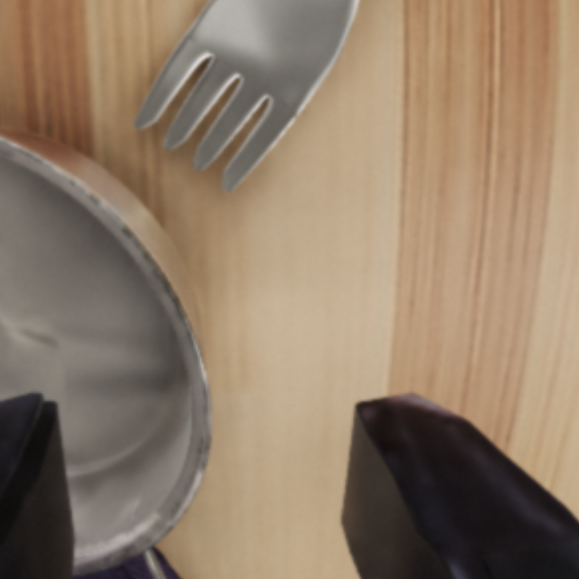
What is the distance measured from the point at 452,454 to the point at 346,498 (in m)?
0.023

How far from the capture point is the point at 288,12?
0.353 ft

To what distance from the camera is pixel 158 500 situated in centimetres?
12.5

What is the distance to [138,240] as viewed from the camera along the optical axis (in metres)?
0.097

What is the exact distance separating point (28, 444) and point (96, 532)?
7.3 cm

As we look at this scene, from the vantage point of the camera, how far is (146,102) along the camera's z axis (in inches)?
4.47

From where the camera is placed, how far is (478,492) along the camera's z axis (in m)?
0.067

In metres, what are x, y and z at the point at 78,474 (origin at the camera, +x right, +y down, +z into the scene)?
(-0.051, 0.047, 0.152)

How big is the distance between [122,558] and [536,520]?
0.303 ft

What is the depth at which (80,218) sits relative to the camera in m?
0.127

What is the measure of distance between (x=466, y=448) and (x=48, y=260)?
0.311 feet

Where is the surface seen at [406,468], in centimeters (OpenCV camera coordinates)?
(1.4, 2.1, 7.2)

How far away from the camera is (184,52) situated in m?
0.111

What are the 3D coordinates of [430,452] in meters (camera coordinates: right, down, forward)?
(0.017, 0.020, 0.075)

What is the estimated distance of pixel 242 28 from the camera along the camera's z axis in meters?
0.110

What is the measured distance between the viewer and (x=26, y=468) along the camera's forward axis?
66 mm

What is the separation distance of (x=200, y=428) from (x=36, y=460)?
0.047 metres
